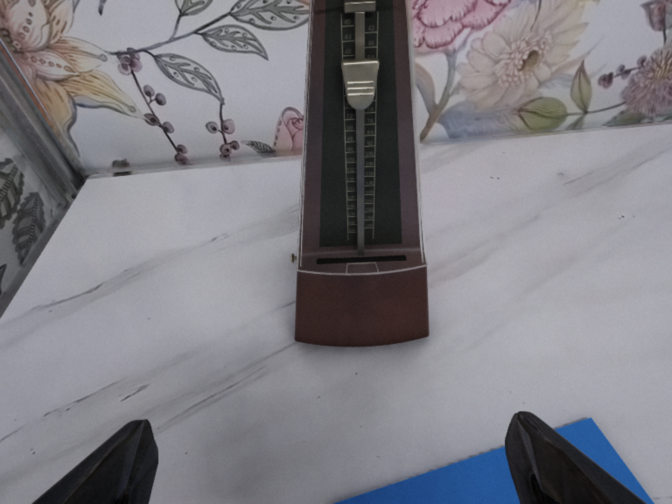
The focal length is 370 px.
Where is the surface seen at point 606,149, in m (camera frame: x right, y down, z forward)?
(0.298, -0.113, 0.407)

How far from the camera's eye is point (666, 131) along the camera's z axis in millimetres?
427

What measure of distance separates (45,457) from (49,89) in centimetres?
36.3

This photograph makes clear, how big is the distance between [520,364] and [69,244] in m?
0.38

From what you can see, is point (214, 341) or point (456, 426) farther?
point (214, 341)

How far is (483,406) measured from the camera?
0.22 m

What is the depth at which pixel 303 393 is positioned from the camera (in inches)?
9.14

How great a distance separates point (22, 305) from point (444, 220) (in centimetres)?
35.5

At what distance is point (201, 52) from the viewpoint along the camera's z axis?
1.248ft

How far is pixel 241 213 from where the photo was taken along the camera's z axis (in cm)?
35.8

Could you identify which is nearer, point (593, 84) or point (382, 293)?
point (382, 293)

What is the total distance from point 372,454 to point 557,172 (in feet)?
1.10

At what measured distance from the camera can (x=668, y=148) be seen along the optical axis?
40.3cm

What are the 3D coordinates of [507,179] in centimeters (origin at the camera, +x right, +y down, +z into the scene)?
(17.4, -7.4, 37.7)

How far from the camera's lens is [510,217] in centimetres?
33.7

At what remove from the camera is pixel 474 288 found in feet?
0.93

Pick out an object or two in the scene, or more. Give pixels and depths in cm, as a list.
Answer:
- brown metronome (381, 229): 18.9 cm

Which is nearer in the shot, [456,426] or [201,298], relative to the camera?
[456,426]
